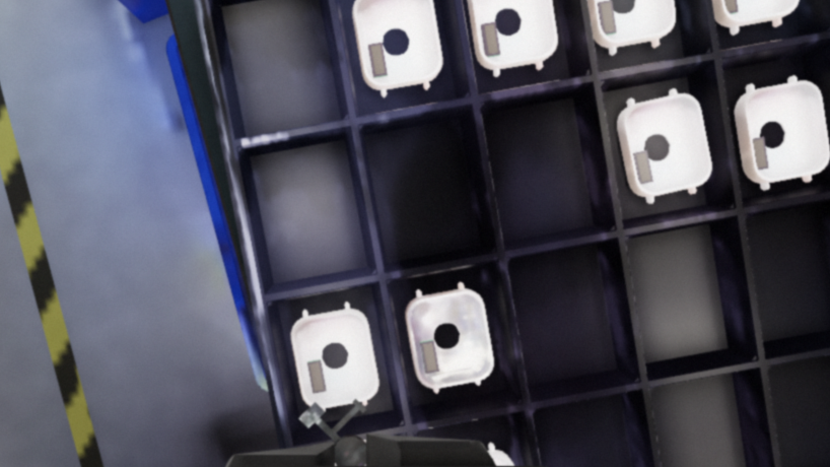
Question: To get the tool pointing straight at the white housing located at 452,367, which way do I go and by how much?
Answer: right 5.3 centimetres / up 1.0 centimetres

